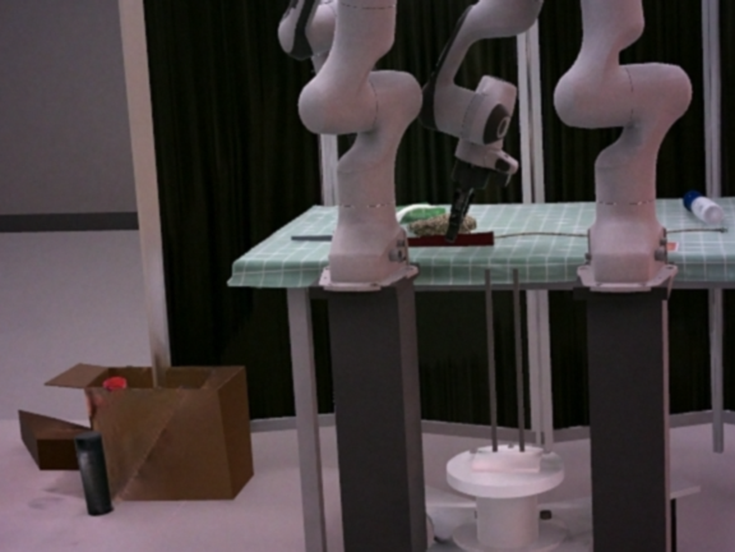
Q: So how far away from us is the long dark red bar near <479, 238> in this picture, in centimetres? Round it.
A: About 323 centimeters from the camera.
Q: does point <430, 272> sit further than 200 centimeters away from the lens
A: yes
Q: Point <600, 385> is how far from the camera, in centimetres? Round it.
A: Maybe 292 centimeters.
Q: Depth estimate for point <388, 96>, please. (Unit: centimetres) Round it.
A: It's roughly 294 centimeters from the lens.
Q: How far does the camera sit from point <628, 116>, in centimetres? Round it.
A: The depth is 282 centimeters.
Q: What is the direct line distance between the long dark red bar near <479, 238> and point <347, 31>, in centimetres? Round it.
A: About 58 centimeters.
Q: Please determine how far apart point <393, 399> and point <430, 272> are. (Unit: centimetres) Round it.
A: It's about 31 centimeters.
